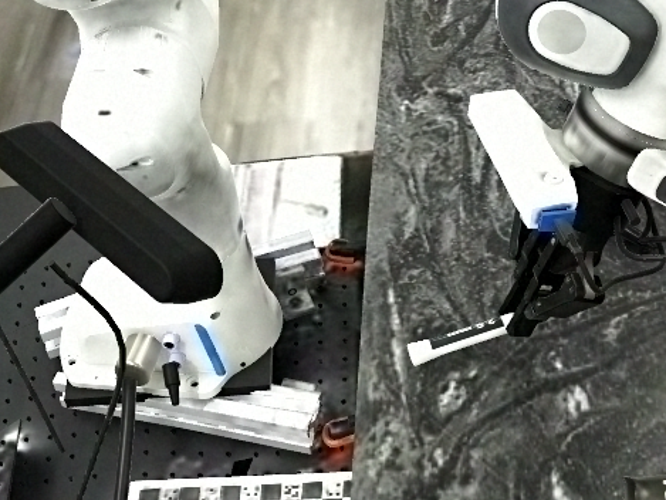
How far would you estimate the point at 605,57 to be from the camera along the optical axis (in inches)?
41.37

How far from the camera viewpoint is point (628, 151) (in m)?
1.101

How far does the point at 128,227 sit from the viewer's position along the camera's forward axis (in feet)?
2.691

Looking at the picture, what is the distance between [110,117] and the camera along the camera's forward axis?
1217mm

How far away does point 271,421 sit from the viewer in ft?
4.849

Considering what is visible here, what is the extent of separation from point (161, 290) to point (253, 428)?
0.729 meters

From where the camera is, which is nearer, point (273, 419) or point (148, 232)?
point (148, 232)

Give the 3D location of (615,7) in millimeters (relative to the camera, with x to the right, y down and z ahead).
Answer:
(192, -164, 1035)

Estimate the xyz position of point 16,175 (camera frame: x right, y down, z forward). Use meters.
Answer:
(-0.179, -0.042, 0.878)

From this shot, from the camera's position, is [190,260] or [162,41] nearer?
[190,260]

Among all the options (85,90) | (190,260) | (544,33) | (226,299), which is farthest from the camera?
(226,299)

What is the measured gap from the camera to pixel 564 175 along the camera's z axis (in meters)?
1.090

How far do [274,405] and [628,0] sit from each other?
0.626 meters

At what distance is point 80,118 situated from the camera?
1229 millimetres

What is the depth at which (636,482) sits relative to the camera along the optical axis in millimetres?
1022

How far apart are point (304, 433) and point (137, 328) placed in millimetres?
190

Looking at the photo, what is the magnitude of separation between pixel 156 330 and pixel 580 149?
0.517 metres

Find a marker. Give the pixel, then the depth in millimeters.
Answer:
[489,327], 1247 millimeters
